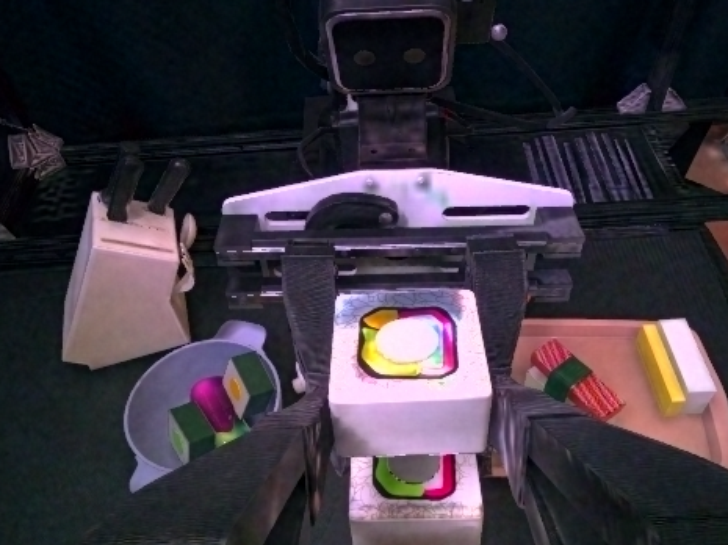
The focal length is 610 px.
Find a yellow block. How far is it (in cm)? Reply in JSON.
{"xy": [670, 406], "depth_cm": 47.1}
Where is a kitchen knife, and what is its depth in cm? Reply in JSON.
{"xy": [119, 210], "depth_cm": 48.0}
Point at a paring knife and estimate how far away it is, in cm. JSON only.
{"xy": [182, 166], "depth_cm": 49.3}
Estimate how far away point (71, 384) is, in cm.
54.9
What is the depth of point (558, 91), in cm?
77.3
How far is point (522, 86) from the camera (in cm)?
77.1
